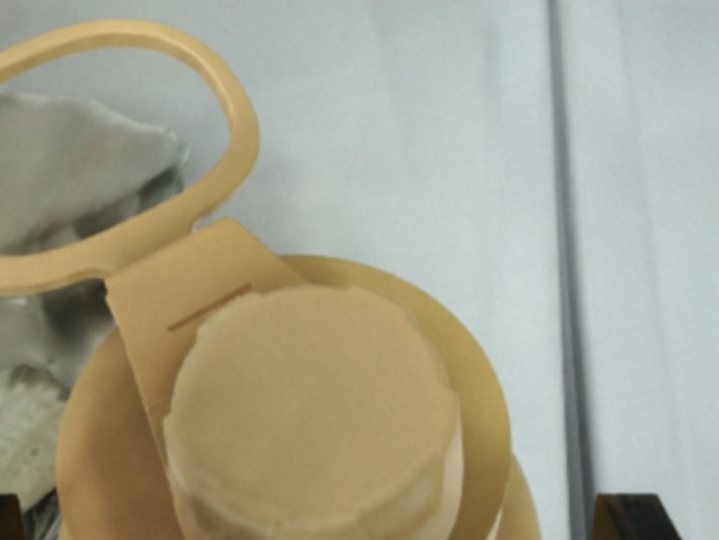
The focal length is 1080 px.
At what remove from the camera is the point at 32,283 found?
0.188 m

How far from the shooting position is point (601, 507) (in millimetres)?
122

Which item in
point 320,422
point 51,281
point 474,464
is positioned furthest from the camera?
point 51,281

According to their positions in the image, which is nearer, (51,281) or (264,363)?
(264,363)

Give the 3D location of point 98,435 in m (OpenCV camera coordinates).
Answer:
(-0.040, 0.025, 0.163)

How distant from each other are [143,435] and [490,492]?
0.053m

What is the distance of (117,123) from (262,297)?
35.2 centimetres

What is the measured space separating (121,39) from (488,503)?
11.3cm

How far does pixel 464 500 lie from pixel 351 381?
2.9cm

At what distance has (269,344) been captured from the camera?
143 mm

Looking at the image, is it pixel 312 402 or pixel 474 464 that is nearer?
pixel 312 402

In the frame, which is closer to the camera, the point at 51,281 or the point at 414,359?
the point at 414,359

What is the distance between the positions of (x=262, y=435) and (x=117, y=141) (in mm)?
357

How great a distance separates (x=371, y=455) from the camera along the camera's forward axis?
13.3 cm

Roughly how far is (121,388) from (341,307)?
0.043 m

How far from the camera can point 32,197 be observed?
1.472 feet

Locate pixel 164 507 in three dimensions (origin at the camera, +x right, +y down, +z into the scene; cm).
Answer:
(-2.8, 3.4, 15.5)

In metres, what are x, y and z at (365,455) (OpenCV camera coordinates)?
(0.001, 0.023, 0.133)

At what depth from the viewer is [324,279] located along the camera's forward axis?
0.591 ft

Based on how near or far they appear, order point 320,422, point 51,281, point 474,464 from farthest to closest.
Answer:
point 51,281 → point 474,464 → point 320,422

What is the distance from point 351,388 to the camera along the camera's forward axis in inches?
5.47

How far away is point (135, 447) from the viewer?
16.1cm

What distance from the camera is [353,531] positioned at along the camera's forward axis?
5.08 inches
